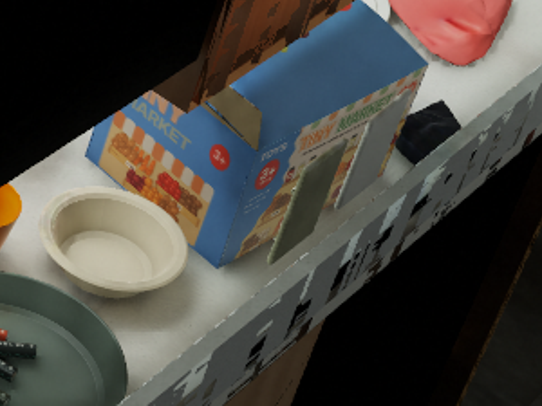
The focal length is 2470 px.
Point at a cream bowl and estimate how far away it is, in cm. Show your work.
Location: (127, 255)
Edges: (41, 241), (185, 241)
Size in pixels = 185 - 41 = 144 px
Real size ≈ 14.7 cm
Depth = focal length * real size / size in pixels = 2470 * 14.7 / 144 = 252.1 cm
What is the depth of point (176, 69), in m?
1.820
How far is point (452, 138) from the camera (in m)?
2.655
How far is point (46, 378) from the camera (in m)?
2.312
